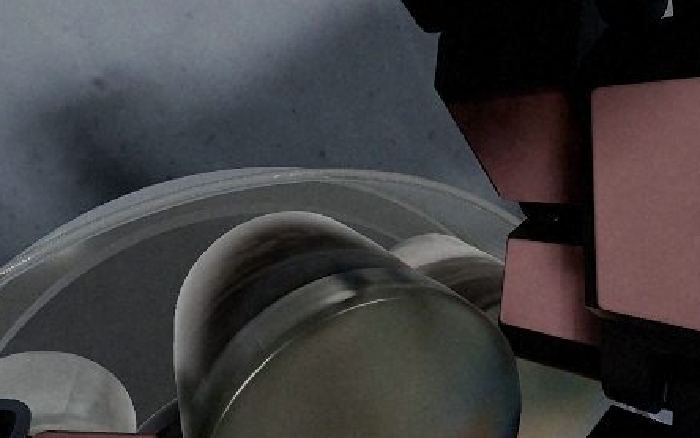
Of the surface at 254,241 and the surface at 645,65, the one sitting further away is the surface at 254,241.
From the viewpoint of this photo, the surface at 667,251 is 62 millimetres away.
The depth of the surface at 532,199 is 109 millimetres.
